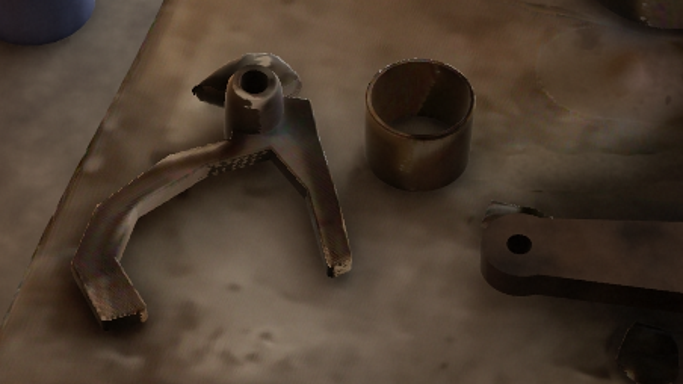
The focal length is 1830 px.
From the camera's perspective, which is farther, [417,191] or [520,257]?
[417,191]

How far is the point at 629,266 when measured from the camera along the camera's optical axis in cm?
92.8

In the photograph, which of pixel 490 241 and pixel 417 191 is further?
pixel 417 191

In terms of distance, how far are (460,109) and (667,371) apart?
0.629 ft

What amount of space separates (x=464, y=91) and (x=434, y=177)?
0.165ft

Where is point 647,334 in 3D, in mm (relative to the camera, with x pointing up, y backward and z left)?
(-73, -937, -157)

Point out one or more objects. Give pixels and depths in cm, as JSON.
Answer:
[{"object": "brown metal bushing", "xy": [446, 161], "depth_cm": 99.2}, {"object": "dark metal shift fork", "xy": [259, 114], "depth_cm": 98.9}, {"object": "dark scrap", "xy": [652, 346], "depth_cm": 93.5}]

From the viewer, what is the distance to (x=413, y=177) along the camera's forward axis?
3.273 ft

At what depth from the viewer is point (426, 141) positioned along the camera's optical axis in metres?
0.974

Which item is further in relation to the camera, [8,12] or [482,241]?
[8,12]

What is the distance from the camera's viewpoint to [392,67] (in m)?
1.006

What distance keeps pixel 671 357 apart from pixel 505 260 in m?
0.098

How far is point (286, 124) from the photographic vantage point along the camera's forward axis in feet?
3.302

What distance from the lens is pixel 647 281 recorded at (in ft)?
3.025

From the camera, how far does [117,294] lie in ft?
3.100

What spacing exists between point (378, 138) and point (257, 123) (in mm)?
67

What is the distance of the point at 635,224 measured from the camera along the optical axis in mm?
946

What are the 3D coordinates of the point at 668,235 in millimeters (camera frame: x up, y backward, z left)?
(-22, -941, -168)
